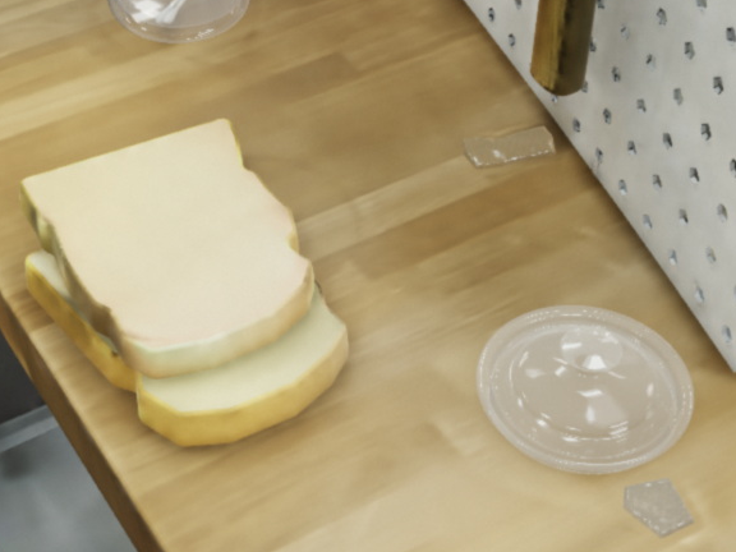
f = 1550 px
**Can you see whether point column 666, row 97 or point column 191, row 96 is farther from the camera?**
point column 191, row 96

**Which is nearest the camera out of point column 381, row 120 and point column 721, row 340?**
point column 721, row 340

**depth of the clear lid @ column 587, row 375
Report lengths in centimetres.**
67.0

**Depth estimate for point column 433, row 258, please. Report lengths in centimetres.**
75.1

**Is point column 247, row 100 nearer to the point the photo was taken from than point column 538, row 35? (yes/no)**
no

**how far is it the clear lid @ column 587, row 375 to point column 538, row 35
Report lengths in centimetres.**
16.3

